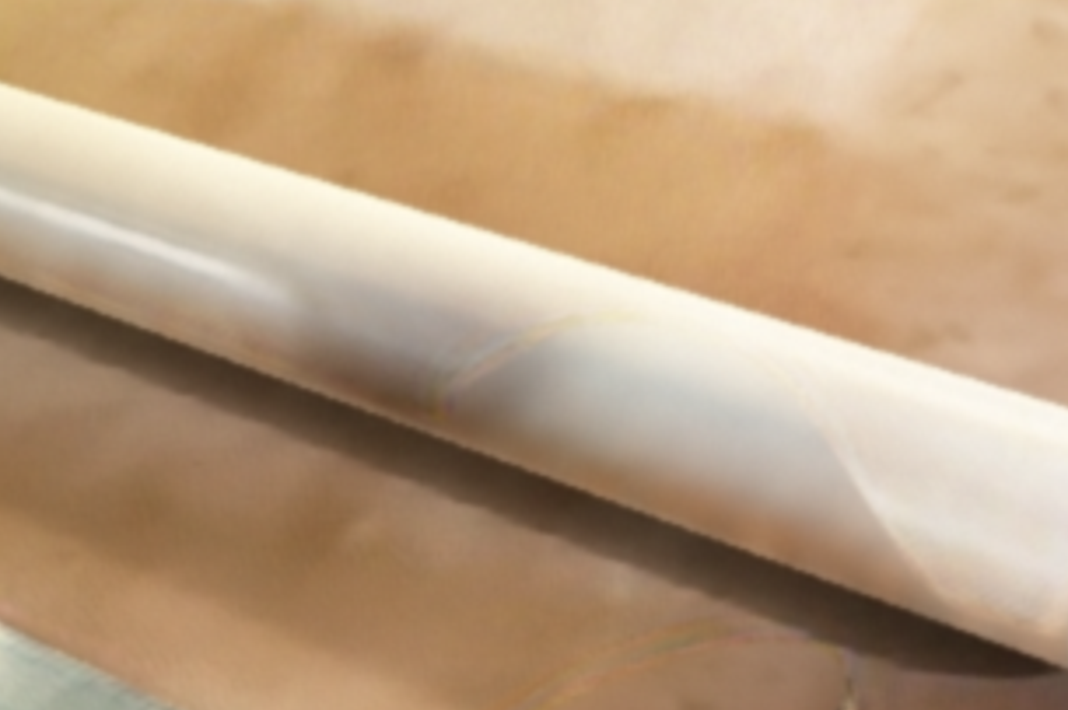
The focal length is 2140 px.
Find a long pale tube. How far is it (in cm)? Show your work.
Pixel: (278, 253)
Endpoints: (403, 422), (468, 228)
Span in the image = √((468 - 403)² + (422 - 228)²) = 205 px
Physical span ≈ 5.8 cm
Distance from the camera = focal length · physical span / span in the image = 2140 · 5.8 / 205 = 60.5 cm
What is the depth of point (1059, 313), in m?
0.621
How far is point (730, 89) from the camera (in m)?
0.724
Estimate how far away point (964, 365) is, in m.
0.613
